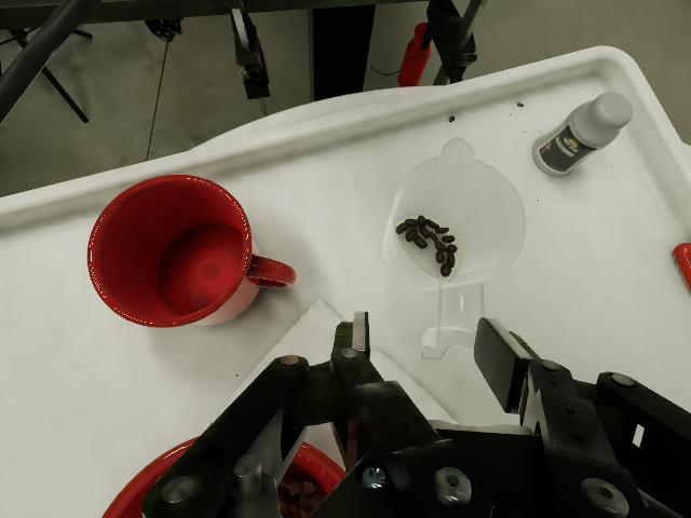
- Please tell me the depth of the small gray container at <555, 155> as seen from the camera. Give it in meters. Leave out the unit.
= 0.304
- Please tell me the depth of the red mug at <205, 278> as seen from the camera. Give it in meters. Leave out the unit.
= 0.279
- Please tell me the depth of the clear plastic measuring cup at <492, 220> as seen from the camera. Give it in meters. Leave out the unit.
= 0.248
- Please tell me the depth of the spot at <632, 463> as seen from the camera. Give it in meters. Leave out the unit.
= 0.099
